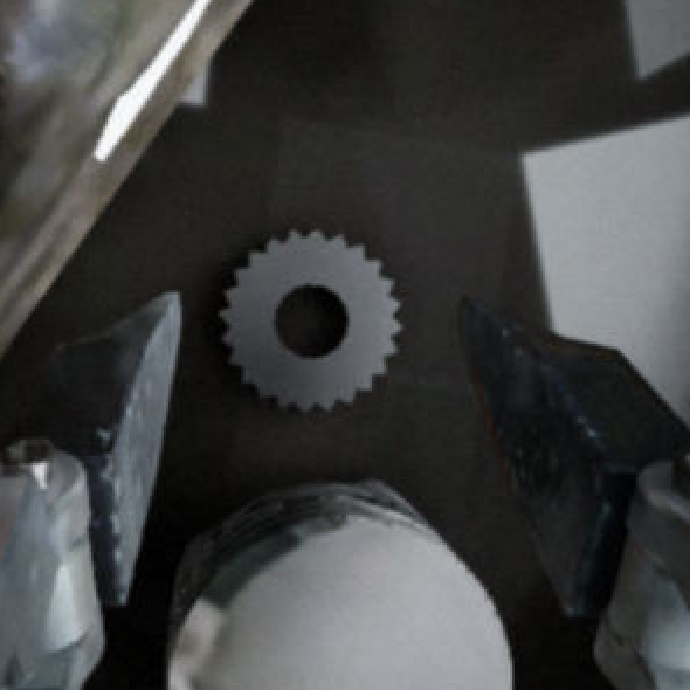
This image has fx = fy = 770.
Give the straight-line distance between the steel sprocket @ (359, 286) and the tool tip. 3.2 cm.
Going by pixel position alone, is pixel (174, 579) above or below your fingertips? Below.
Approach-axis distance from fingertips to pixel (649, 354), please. 3.6 cm.
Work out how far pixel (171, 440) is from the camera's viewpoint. 17.2 cm.
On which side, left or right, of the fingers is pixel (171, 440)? Left.
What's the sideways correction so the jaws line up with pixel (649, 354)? 7.9 cm to the right.
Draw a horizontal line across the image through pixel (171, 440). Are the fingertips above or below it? Above.
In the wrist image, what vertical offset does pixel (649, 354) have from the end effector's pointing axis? 2.7 cm down.
